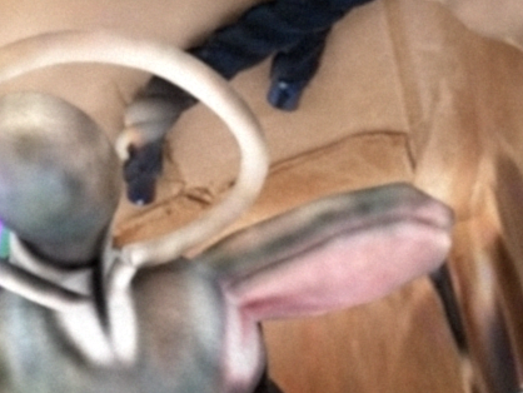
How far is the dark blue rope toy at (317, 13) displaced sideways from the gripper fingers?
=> 58mm right or so.
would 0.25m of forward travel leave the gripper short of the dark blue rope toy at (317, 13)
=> No
